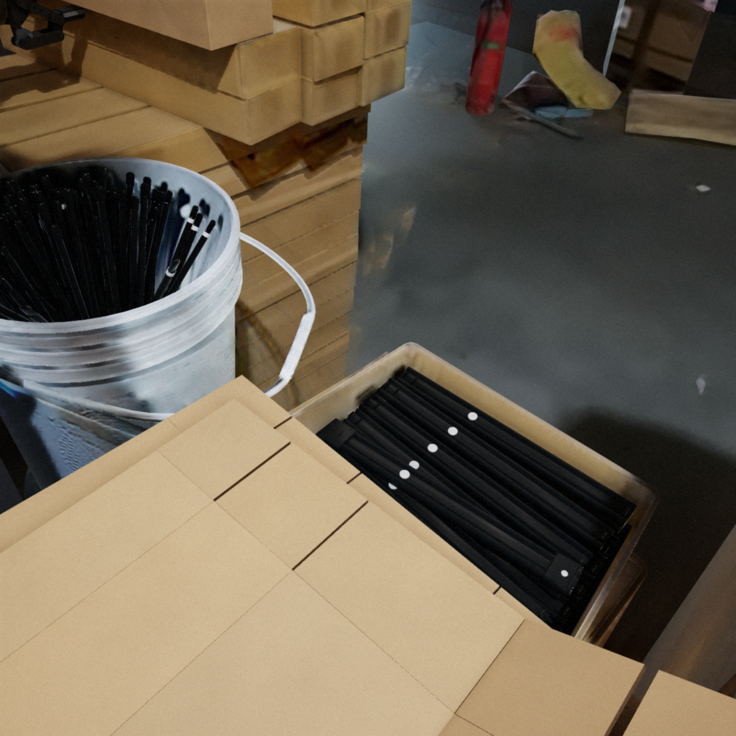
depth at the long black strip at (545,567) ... 23.1 inches
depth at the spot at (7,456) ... 53.7 inches
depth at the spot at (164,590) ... 12.2 inches
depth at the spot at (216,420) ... 15.4 inches
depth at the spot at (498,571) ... 23.6 inches
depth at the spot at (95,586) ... 12.2 inches
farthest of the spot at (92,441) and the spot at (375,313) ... The spot at (375,313)
